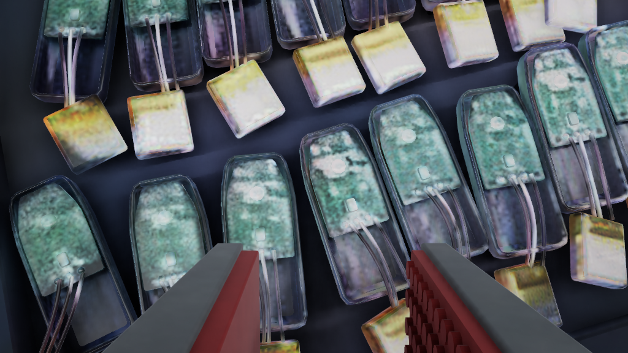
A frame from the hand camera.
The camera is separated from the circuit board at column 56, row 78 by 0.160 meters.
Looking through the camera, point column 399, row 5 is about 0.168 meters away.
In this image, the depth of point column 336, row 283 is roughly 0.143 meters.
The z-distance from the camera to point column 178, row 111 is 0.153 meters.
